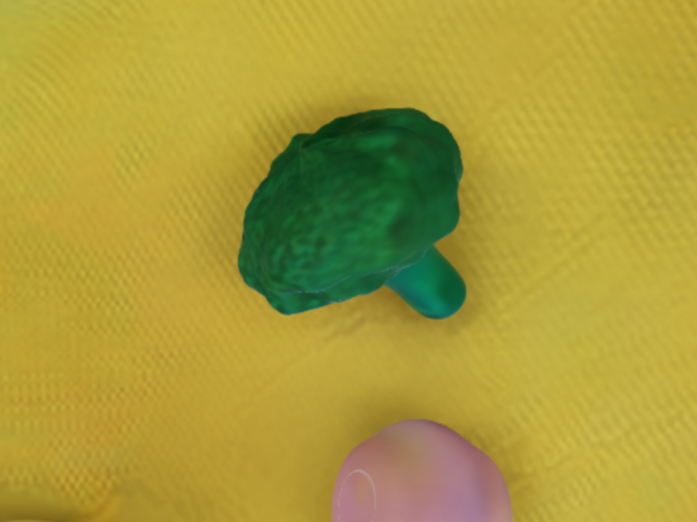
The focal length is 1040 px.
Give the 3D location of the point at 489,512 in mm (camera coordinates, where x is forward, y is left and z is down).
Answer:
(225, -31, 55)

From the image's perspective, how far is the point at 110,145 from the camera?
264 millimetres

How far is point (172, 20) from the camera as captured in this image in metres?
0.262

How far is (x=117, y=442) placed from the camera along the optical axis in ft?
0.869

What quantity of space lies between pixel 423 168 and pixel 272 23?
0.223ft

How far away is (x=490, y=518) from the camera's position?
8.88 inches

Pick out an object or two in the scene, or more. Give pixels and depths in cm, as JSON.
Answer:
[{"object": "green toy broccoli", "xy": [335, 227], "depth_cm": 21.1}, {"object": "pink ball", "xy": [407, 498], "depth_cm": 22.0}]

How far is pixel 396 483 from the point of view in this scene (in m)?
0.222

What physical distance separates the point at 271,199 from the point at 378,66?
5.4 cm

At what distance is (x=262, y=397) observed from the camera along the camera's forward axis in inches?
10.31

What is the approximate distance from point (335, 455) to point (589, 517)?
6.5 centimetres

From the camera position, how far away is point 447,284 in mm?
243

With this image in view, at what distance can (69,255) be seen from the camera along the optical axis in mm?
265

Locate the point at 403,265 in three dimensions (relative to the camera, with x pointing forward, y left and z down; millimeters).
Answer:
(223, -12, 1)
